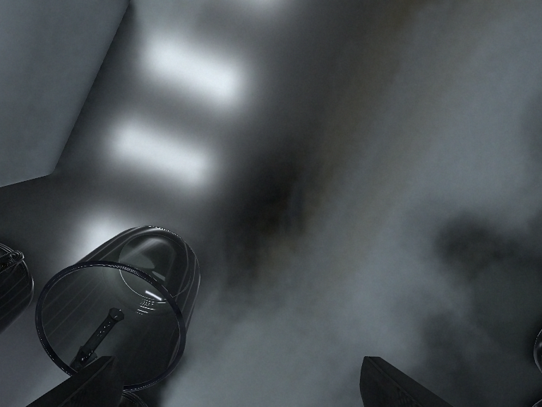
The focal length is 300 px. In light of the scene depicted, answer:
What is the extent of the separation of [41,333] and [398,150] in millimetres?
161

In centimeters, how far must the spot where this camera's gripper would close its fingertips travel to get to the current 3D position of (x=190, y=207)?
7.6

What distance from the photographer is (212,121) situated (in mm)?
130

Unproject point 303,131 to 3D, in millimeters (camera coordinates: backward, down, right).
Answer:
(-134, -32, 14)

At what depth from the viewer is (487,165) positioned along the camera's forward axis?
5.58 inches

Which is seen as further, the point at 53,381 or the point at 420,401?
the point at 53,381

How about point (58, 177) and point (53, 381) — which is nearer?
point (58, 177)

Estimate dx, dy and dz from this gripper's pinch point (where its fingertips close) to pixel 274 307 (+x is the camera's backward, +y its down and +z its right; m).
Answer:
(-0.064, 0.001, 0.011)

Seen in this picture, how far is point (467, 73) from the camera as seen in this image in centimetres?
13.1

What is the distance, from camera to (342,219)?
0.145 m

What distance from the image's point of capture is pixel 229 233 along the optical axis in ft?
0.475

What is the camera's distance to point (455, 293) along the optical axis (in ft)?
0.521

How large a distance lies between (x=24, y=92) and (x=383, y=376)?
0.451 feet

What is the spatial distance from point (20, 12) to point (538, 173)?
20.2 cm

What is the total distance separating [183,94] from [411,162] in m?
0.106

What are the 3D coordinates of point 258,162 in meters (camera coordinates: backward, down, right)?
(-0.136, -0.019, -0.006)

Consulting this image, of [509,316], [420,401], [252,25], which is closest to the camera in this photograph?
[420,401]

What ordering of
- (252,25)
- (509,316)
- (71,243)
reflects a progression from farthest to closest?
1. (509,316)
2. (71,243)
3. (252,25)

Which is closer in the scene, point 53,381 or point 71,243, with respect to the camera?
point 71,243

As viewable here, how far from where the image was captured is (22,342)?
0.157 metres

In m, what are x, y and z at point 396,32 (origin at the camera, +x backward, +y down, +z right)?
(-0.125, -0.069, 0.050)

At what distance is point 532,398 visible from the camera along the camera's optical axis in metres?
0.179

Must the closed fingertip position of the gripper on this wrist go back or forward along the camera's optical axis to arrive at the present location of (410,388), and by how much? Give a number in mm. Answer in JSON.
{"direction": "back", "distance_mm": 18}

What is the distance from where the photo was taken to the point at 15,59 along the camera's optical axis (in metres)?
0.080

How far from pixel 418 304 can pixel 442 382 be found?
53mm

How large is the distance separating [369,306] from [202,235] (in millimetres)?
93

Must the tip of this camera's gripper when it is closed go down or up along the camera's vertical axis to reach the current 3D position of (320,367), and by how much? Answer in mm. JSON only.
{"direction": "down", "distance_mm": 37}
